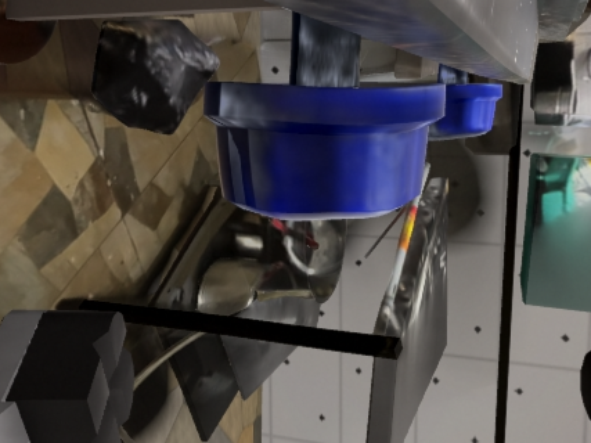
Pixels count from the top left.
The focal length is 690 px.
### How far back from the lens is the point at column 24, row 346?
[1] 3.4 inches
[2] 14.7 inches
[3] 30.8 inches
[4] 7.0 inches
1

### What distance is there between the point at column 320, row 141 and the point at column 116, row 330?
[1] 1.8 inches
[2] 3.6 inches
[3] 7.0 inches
1

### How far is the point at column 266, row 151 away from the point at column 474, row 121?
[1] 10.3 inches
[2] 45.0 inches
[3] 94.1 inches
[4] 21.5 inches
1

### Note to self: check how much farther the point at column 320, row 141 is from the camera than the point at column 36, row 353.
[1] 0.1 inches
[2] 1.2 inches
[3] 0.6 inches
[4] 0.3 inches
2

